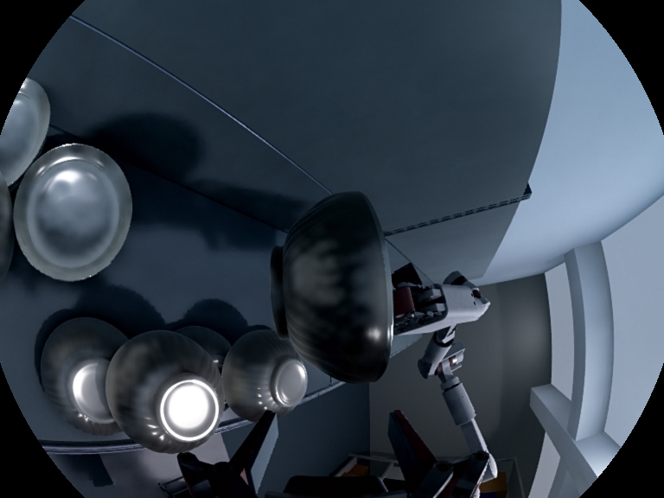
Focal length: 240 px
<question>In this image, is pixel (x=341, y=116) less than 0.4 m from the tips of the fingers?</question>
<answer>yes</answer>
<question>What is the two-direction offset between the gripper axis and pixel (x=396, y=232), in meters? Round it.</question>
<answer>right by 0.13 m / up by 0.20 m</answer>
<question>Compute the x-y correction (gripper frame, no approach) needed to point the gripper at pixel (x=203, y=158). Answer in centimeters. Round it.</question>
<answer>left by 14 cm / up by 23 cm</answer>
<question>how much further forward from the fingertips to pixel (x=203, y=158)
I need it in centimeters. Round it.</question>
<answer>6 cm</answer>
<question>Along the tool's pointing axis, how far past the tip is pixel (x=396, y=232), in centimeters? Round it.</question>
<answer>32 cm</answer>
